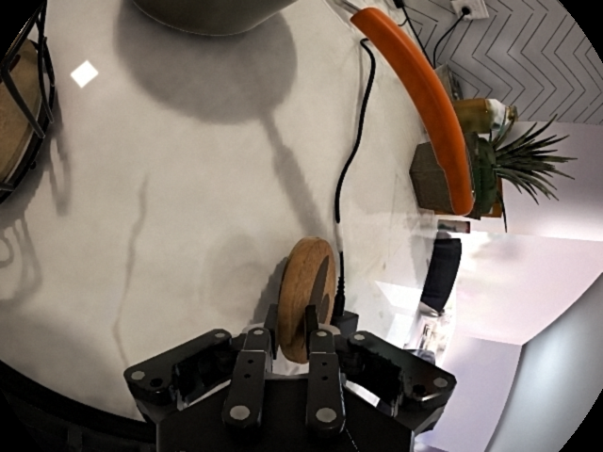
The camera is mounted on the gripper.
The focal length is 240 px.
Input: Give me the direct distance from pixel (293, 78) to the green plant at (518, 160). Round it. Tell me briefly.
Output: Around 47 cm, point to point.
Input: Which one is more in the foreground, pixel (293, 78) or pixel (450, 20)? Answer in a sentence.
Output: Pixel (293, 78) is in front.
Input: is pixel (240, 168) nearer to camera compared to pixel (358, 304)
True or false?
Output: true
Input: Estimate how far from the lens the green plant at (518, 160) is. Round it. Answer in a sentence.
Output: That's 33 cm.
